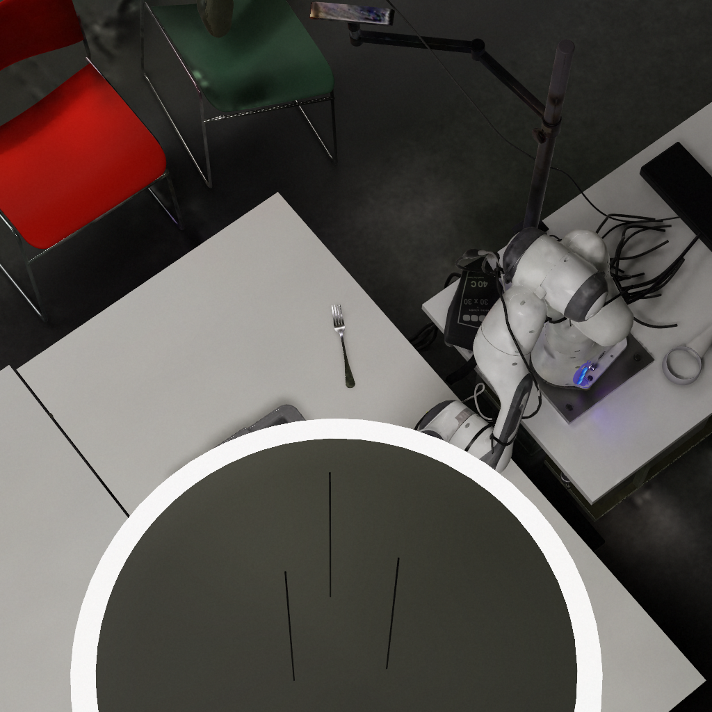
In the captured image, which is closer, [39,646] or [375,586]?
[375,586]

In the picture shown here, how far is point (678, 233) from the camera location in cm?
430.1

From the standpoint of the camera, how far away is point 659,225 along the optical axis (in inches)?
168.91

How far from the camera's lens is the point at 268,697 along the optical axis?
2030mm

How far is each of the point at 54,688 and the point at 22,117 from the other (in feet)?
5.339

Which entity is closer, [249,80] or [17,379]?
[17,379]

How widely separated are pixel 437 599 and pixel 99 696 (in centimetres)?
40.2

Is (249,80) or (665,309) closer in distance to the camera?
(665,309)

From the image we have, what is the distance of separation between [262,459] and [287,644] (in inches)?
9.83

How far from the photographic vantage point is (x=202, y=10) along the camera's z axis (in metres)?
4.703

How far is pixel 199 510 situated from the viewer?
215.1 centimetres

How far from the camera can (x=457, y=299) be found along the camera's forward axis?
4.150m

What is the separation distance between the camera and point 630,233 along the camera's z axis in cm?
430.0

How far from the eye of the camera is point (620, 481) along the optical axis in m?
4.061

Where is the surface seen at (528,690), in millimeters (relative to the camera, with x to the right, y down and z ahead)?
(194, 377, 2058)

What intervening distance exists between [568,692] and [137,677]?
19.30 inches

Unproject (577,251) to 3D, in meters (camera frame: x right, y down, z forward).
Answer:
(0.428, -0.202, 3.540)
